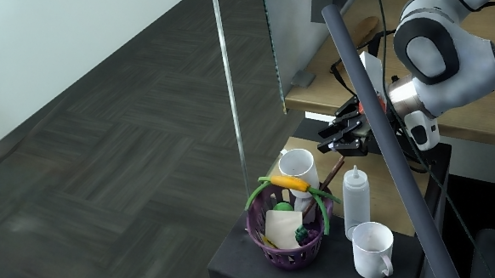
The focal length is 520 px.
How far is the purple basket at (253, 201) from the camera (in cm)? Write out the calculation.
True size: about 18.1 cm
Opposite edges: (269, 261), (303, 180)
Size in pixels = sqrt((303 - 269)^2 + (261 - 180)^2) = 88 px
Distance from the camera = focal length * true size / size in pixels = 520 * 18.1 / 88 = 107.0 cm
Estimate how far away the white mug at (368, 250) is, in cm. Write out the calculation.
True size: about 7.0 cm
Opposite edges: (352, 250), (391, 250)
Size in pixels = 391 - 352 = 39 px
Distance from the camera = focal length * true size / size in pixels = 520 * 7.0 / 39 = 93.3 cm
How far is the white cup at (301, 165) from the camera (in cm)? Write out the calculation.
True size: about 8.0 cm
Opposite edges: (280, 157), (317, 172)
Size in pixels = sqrt((317 - 280)^2 + (172 - 157)^2) = 40 px
Distance from the camera = focal length * true size / size in pixels = 520 * 8.0 / 40 = 104.0 cm
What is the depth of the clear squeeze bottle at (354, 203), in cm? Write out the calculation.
True size: about 4.9 cm
Opposite edges: (343, 203), (369, 203)
Size in pixels = 369 - 343 = 26 px
Distance from the camera = focal length * true size / size in pixels = 520 * 4.9 / 26 = 98.0 cm
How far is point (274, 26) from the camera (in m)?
1.096
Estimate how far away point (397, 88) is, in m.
0.891
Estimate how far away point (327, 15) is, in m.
0.711
